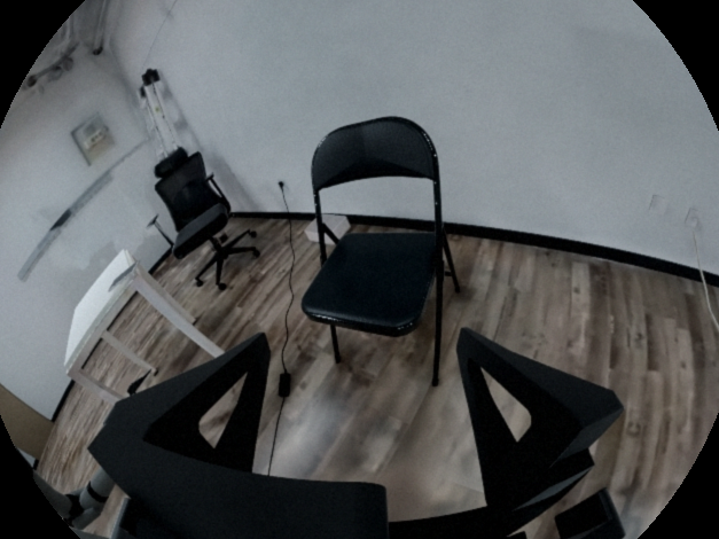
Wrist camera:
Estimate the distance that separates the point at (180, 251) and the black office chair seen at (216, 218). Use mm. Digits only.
346

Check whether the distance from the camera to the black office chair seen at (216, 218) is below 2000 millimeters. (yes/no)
yes

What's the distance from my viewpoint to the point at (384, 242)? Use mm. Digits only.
910

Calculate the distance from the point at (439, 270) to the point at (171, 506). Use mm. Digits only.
786

